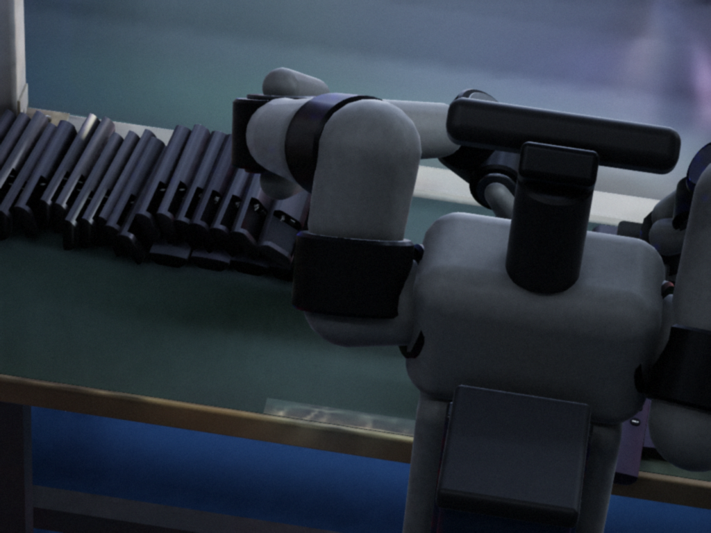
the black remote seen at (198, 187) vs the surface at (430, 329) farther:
black remote seen at (198, 187)
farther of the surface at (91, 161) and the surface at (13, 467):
surface at (13, 467)
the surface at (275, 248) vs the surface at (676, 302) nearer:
surface at (676, 302)
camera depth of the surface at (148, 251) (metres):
2.73
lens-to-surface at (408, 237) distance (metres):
2.78
